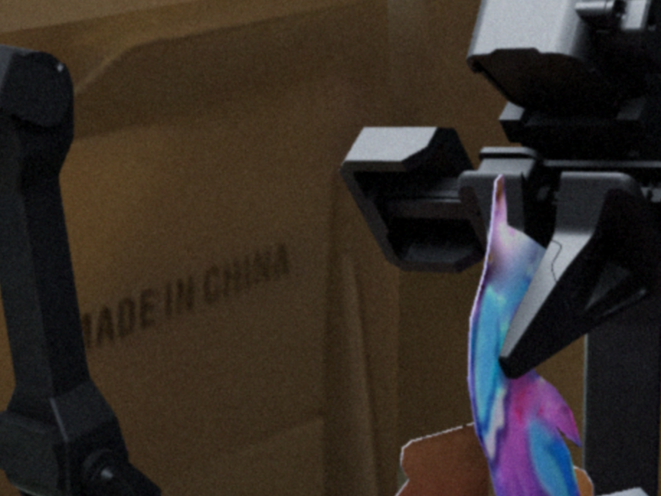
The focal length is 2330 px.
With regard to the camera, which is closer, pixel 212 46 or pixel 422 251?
pixel 422 251

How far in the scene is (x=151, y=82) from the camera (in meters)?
2.646

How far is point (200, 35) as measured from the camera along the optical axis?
2.696m

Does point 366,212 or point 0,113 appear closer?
point 366,212

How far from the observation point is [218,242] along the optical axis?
2.780 meters

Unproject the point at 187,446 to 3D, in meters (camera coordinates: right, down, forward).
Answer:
(-0.170, 0.237, 2.782)

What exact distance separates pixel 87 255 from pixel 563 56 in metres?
1.834

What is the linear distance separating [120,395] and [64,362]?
1160mm

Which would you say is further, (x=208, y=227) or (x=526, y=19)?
(x=208, y=227)

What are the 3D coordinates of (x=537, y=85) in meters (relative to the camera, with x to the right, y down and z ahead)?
(0.076, -0.059, 0.850)

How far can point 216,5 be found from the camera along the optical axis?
270.9cm

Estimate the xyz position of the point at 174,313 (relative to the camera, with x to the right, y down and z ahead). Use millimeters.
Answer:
(-183, 77, 2739)

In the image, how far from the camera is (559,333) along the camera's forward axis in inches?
32.77

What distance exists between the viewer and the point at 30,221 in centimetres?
148.8

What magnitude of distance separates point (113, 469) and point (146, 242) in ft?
3.775

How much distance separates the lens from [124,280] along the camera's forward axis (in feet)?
8.745

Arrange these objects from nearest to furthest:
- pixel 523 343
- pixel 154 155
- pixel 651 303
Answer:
pixel 523 343, pixel 651 303, pixel 154 155

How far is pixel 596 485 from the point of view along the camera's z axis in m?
1.229

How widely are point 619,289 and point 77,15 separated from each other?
70.27 inches

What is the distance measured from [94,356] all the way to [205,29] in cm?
40.0

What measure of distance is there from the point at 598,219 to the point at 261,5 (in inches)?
77.45

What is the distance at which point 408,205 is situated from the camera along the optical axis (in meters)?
0.905

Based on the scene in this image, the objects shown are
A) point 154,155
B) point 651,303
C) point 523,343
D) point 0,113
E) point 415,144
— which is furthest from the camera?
point 154,155
